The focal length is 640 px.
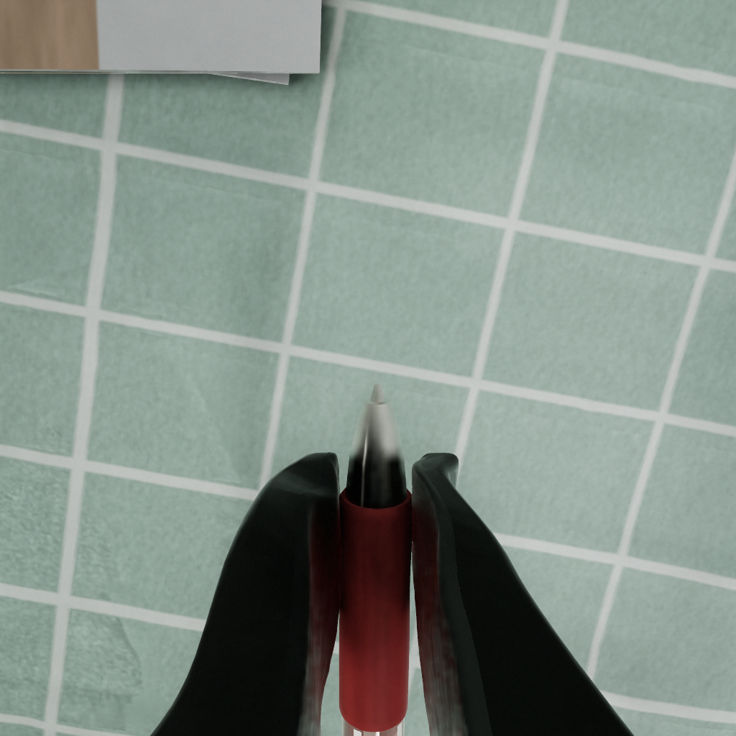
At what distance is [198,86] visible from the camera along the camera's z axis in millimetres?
144

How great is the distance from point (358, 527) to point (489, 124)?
99 millimetres

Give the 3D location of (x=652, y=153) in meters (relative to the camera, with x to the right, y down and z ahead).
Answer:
(0.065, -0.049, 0.147)

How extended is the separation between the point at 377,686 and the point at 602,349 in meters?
0.097

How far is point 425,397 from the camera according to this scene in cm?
15.9

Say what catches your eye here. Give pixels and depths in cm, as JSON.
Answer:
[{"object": "red pen", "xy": [381, 605], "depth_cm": 9.4}]

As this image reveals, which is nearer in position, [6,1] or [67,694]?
[6,1]

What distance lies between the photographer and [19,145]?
0.147m

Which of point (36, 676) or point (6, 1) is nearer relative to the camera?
point (6, 1)

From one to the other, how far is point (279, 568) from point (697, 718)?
162 mm

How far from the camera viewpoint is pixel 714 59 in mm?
142

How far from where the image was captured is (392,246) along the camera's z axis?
15.2cm

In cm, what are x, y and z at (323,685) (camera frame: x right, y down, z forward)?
(-0.6, 4.4, 9.0)

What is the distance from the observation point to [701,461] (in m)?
0.162

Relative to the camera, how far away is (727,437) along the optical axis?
0.160 m

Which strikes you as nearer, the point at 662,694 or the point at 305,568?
the point at 305,568

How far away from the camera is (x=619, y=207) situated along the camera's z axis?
14.9 centimetres

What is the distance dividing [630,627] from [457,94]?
0.467 feet
